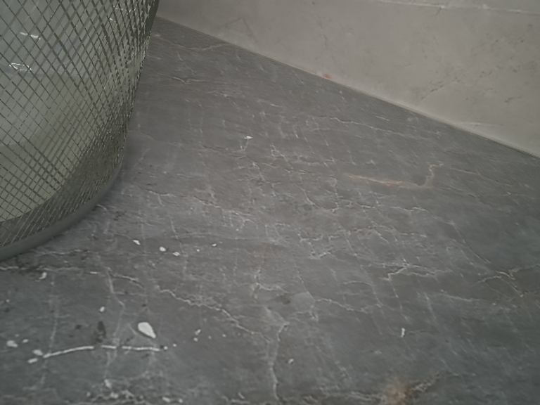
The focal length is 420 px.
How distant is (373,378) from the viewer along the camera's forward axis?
0.673 feet

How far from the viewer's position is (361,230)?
286 mm

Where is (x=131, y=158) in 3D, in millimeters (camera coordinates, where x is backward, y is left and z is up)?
(-266, 87, 28)

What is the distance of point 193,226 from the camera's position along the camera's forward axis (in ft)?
0.790

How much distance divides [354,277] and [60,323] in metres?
0.157

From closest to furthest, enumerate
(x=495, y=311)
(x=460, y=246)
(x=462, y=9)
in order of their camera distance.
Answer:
(x=495, y=311) < (x=460, y=246) < (x=462, y=9)

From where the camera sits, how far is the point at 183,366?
0.591ft

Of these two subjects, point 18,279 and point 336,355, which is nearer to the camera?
point 18,279

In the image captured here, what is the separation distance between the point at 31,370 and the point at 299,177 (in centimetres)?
20.2

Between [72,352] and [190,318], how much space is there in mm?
51

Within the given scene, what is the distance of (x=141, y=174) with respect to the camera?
10.18 inches

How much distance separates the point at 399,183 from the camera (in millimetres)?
346

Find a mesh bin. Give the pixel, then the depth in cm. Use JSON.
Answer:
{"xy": [29, 233], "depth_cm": 19.1}

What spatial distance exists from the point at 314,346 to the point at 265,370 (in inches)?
1.18

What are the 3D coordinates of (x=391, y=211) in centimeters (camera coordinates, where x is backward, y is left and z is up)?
(-31.3, -9.0, -0.7)

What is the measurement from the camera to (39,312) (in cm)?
17.8

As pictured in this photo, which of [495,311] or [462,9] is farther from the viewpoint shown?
[462,9]

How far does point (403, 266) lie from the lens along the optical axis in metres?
0.273
